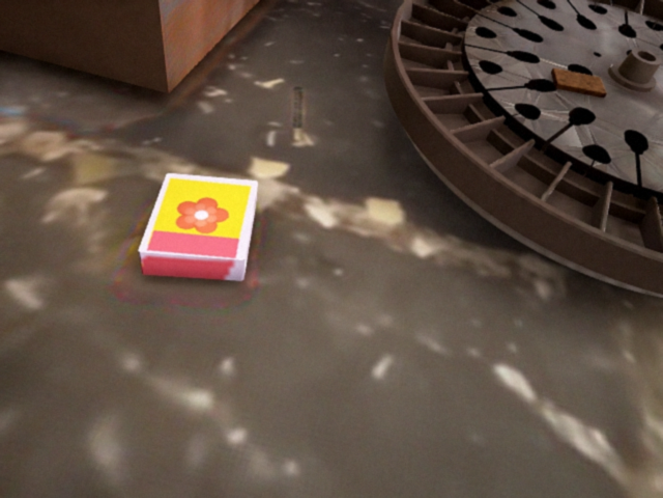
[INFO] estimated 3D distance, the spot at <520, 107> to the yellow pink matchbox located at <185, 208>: 115 mm
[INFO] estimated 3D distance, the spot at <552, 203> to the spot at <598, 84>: 60 mm
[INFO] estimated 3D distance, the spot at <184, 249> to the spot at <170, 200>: 20 mm
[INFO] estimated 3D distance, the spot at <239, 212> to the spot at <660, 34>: 202 mm
